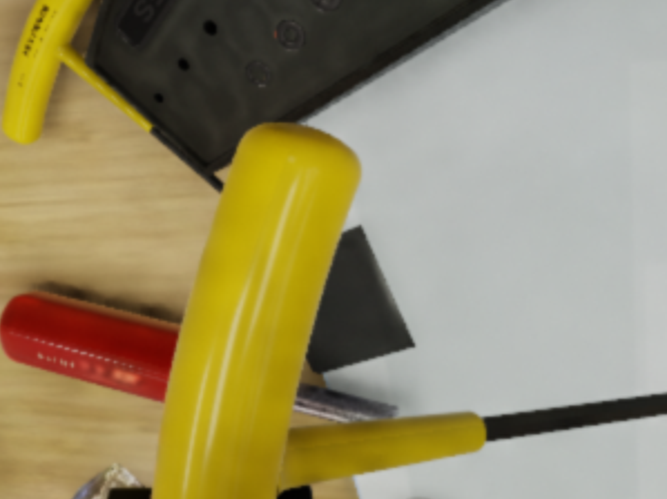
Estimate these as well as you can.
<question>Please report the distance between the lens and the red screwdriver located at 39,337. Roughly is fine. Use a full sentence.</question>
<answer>The distance from the camera to the red screwdriver located at 39,337 is 33 centimetres.</answer>
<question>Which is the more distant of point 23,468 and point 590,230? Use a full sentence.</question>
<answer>Comparing point 590,230 and point 23,468, the more distant object is point 23,468.</answer>
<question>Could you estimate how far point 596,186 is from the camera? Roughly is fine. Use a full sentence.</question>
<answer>The estimated depth of point 596,186 from the camera is 27 centimetres.</answer>
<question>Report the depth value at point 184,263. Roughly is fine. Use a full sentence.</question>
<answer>The depth of point 184,263 is 33 centimetres.</answer>
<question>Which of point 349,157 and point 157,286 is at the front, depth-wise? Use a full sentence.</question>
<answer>Checking point 349,157 against point 157,286, the one with less depth is point 349,157.</answer>
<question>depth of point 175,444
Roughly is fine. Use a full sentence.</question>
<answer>The depth of point 175,444 is 10 centimetres.</answer>
